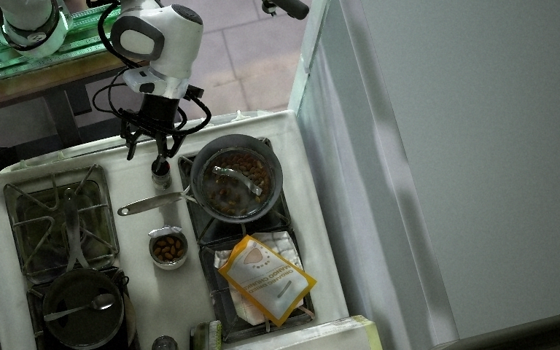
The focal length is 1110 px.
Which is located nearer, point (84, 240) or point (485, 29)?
point (485, 29)

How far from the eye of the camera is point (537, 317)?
6.169ft

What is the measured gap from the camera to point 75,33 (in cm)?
280.8

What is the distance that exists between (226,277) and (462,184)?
67.0 cm

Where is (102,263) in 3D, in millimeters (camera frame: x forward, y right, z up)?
(2497, -398, -199)

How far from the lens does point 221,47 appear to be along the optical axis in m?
3.61

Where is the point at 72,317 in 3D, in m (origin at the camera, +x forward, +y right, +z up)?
(2.390, -0.446, -0.306)

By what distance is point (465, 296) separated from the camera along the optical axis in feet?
6.17

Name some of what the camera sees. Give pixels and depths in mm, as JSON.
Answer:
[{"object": "grate", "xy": [12, 184], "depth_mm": 2469}, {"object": "black pot", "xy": [92, 329], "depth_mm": 2386}, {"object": "utensil", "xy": [101, 301], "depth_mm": 2399}, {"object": "grey frying pan", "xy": [201, 156], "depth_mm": 2494}, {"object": "clear glass lid", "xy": [241, 185], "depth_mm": 2484}]

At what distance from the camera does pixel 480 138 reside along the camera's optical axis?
1957 mm

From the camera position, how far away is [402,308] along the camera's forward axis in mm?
2060

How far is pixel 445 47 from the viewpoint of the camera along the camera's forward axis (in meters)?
2.00

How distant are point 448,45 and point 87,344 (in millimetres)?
1003

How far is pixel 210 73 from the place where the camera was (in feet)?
11.75

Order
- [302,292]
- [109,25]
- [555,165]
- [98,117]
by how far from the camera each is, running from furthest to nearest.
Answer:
[98,117] → [109,25] → [302,292] → [555,165]

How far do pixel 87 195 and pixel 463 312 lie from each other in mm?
1020

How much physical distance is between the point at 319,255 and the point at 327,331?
30.1cm

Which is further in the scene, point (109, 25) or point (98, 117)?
point (98, 117)
